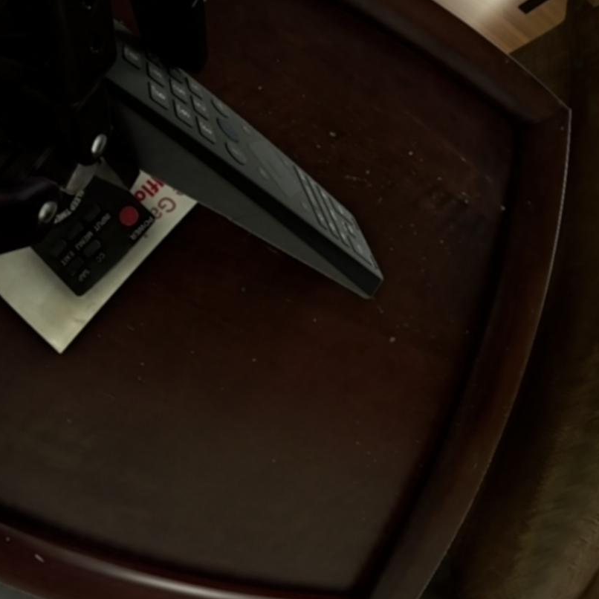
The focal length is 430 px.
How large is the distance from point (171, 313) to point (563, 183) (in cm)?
28.2

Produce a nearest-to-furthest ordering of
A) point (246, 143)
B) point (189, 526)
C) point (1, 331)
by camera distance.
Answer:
point (246, 143) < point (1, 331) < point (189, 526)

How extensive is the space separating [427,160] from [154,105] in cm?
20.6

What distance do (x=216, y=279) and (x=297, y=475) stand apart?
0.12 metres

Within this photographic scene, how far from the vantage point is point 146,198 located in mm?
196

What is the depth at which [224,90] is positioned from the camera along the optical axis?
21.5cm

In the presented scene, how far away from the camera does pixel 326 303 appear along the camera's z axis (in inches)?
9.44

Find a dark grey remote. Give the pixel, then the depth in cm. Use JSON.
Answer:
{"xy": [269, 196], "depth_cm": 13.5}

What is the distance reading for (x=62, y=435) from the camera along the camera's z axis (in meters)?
0.20

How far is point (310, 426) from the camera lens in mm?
240

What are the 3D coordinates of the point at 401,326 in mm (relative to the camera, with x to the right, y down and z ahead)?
(62, 17, 257)

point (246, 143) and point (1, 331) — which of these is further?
point (1, 331)

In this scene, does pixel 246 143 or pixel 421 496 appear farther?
pixel 421 496

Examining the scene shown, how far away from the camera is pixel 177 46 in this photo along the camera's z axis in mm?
113

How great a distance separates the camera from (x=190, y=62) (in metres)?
0.12

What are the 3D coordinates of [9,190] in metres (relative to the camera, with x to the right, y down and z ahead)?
(-0.049, -0.018, 0.060)

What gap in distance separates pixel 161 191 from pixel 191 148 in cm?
9.7

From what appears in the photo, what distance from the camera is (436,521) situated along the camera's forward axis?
0.25m
